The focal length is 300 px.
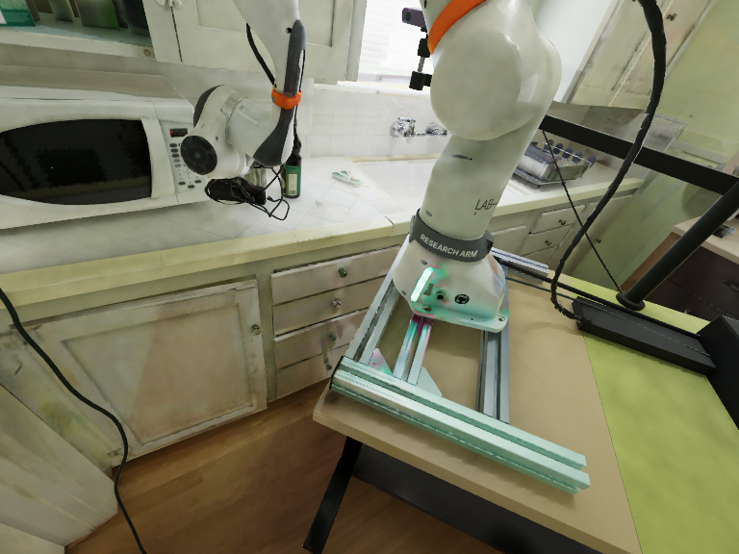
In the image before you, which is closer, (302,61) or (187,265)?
(302,61)

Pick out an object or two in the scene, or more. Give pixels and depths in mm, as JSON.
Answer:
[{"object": "drawer", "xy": [303, 369], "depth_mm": 1257}, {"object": "cabinet door", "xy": [604, 59], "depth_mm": 1373}]

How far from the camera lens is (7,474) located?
672 mm

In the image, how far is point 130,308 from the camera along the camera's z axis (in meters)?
0.701

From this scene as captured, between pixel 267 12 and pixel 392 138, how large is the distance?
104.1 cm

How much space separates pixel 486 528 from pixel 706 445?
0.864 meters

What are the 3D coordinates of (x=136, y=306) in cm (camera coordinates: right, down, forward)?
(-54.1, 6.8, 70.5)

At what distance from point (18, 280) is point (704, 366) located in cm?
131.9

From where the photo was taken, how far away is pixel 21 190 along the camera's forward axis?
2.036 feet

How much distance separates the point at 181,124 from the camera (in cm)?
71.6

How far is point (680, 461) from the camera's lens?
0.455 meters

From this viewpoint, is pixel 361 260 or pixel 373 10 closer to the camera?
pixel 361 260

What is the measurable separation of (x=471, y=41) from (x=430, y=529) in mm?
1454

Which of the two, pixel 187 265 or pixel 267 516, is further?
pixel 267 516

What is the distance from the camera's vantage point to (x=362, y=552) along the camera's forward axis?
1.059 meters

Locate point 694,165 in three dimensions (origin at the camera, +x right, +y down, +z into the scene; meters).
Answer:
(0.631, -0.216, 0.591)

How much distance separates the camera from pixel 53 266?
611mm

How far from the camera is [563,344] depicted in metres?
0.601
